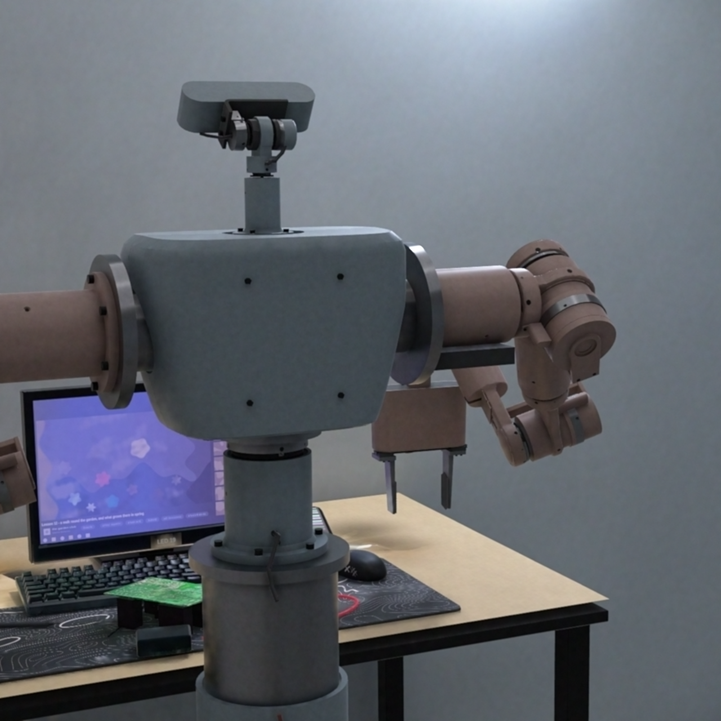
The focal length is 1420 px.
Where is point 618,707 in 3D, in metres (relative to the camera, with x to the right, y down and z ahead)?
(0.568, 0.763, 3.123)

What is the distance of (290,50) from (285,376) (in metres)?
1.257

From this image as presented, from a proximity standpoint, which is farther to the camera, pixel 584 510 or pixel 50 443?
pixel 584 510

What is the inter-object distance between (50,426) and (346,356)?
0.836 meters

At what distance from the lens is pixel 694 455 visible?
3116mm

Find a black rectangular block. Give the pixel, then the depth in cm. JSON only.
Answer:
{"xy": [171, 635], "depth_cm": 192.5}

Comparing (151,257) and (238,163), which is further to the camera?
(238,163)

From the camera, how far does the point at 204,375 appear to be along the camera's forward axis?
148.3 centimetres

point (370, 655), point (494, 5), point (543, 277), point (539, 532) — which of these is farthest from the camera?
point (539, 532)

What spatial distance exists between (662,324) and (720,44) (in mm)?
601

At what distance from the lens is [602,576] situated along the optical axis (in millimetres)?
3060

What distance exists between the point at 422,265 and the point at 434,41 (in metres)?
1.243

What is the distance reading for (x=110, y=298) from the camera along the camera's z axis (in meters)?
1.469

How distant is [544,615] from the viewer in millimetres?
2134

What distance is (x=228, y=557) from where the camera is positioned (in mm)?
1581

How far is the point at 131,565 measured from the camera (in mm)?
2230

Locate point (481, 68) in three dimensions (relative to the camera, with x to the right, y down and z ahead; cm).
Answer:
(23.7, -57.2, 278.4)

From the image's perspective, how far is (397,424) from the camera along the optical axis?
2.142 meters
